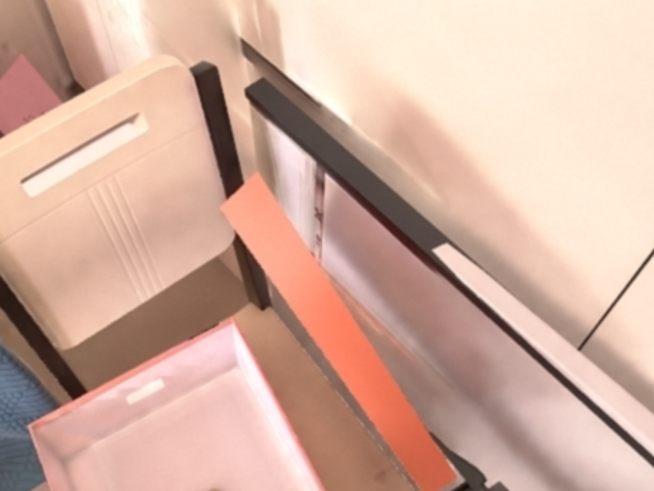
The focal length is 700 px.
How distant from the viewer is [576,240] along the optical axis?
0.69 m

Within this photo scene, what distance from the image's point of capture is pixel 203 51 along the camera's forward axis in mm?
1092

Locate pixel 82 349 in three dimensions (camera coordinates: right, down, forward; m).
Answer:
(-0.567, 0.243, 1.572)

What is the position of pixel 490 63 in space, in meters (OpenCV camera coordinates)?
(0.145, -0.163, 0.643)

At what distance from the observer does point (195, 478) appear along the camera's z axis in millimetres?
957

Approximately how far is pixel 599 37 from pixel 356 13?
28.0cm

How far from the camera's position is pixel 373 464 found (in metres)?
1.02

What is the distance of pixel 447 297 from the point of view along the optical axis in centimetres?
82.7

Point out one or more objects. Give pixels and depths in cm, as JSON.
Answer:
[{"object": "beige folding chair", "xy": [95, 227], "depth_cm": 81.7}, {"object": "coral box lid", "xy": [290, 258], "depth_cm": 63.9}]

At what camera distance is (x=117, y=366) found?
61.03 inches

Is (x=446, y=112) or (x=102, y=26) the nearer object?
(x=446, y=112)

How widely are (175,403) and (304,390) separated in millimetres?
199

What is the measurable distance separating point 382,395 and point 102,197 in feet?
1.33

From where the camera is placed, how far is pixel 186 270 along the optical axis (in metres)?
0.97

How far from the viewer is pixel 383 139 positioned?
845 mm

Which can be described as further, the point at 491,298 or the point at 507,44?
the point at 491,298

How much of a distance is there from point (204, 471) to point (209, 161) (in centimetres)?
43.6

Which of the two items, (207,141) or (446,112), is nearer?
(446,112)
